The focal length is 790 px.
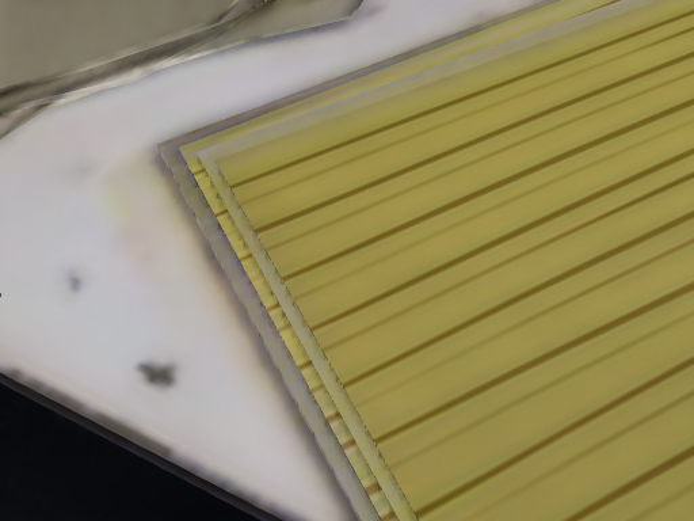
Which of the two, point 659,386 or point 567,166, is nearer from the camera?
point 659,386

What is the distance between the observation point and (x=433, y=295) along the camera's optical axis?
320 millimetres

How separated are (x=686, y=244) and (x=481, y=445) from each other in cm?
13.0

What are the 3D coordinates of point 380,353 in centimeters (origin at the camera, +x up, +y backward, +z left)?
(-3.6, -30.5, -1.3)

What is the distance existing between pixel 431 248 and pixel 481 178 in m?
0.046

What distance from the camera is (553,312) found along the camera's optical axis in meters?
0.315

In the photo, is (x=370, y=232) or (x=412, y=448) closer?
(x=412, y=448)

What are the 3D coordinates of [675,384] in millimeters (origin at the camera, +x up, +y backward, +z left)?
(-47, -297, -124)

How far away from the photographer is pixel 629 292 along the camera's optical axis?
320mm

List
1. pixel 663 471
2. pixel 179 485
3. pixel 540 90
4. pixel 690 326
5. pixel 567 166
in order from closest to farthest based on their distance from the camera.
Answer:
pixel 663 471 < pixel 690 326 < pixel 567 166 < pixel 540 90 < pixel 179 485

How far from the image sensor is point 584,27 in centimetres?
41.3

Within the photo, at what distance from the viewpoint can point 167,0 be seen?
16.29 inches

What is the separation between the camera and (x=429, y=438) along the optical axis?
0.285m

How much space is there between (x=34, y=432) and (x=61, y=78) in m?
0.831

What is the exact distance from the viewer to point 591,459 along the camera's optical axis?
28.0 centimetres

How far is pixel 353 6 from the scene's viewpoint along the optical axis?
426mm

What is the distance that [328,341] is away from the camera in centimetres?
30.8

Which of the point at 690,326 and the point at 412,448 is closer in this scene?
the point at 412,448

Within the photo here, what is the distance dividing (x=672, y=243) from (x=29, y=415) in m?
1.006

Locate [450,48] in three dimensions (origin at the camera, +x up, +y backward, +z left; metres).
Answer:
(0.110, -0.410, -0.054)

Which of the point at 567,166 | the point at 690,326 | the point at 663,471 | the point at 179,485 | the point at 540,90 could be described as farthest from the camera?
the point at 179,485

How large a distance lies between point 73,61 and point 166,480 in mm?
779

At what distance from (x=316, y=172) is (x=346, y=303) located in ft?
0.231
